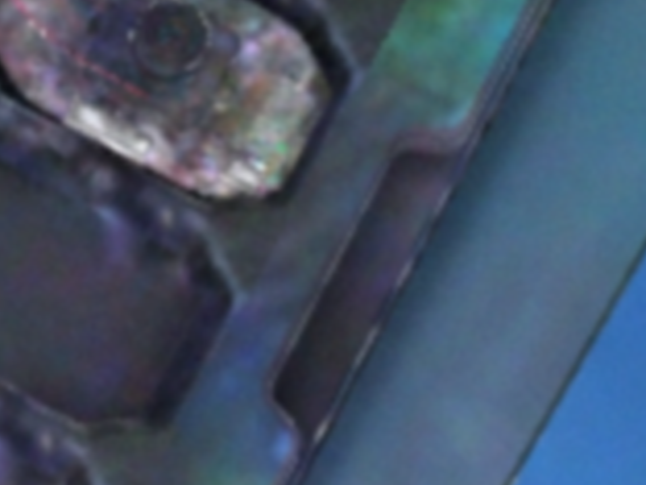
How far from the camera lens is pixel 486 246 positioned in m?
1.445

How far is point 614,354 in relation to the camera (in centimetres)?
221.6

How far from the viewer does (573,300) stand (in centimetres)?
144.5

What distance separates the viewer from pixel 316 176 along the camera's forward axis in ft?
4.627

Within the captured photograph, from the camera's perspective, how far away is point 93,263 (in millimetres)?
1412

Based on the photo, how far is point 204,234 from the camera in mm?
1405

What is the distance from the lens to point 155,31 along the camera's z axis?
139.2 cm

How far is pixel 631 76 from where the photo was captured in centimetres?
145.7

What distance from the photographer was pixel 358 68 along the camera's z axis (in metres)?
1.416
